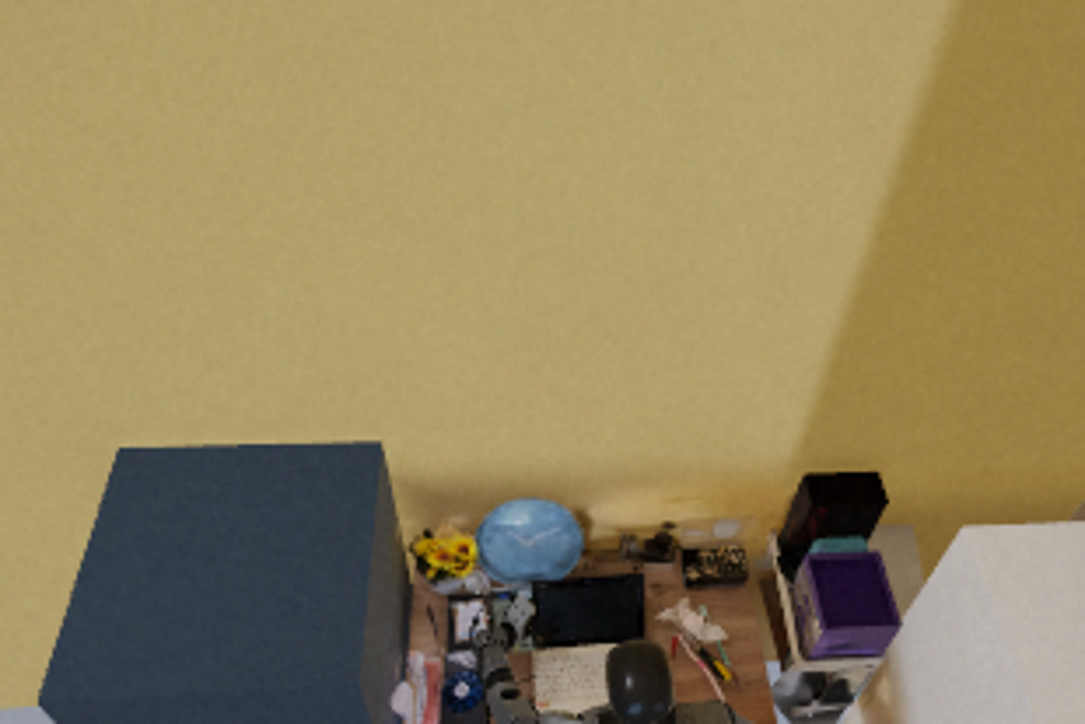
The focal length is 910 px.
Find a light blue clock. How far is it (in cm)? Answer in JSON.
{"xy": [551, 554], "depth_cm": 215.5}
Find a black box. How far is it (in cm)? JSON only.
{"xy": [810, 515], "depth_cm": 203.0}
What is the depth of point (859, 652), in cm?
203.5
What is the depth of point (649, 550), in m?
2.17
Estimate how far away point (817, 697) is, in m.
2.26
